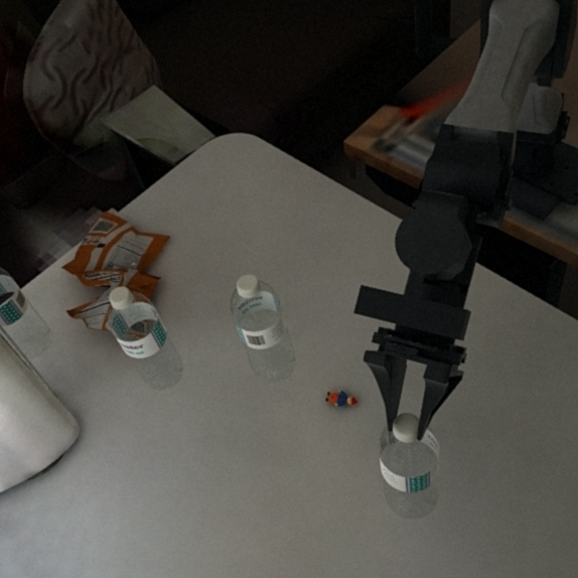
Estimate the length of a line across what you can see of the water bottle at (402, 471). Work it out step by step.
True size: about 6.0 cm
Edge pixels: (381, 471), (438, 471)
Apparent size = 438 - 381 = 57 px
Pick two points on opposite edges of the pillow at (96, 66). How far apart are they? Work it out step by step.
True size: about 37.2 cm
Edge pixels: (68, 157), (117, 3)
Apparent size = sqrt((117 - 68)^2 + (157 - 3)^2) = 162 px
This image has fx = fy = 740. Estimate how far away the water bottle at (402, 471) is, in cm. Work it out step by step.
Depth = focal length * true size / apparent size = 740 * 6.0 / 57 = 77.9 cm
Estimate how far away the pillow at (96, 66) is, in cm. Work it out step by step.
Depth = focal length * true size / apparent size = 740 * 37.2 / 162 = 169.9 cm
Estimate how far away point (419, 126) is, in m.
1.304
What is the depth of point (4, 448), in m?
0.943
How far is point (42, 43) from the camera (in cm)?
161.7
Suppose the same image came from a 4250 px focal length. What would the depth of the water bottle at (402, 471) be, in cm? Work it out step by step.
Depth = focal length * true size / apparent size = 4250 * 6.0 / 57 = 447.4 cm
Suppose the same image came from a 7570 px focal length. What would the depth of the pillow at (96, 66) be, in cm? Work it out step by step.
Depth = focal length * true size / apparent size = 7570 * 37.2 / 162 = 1738.3 cm
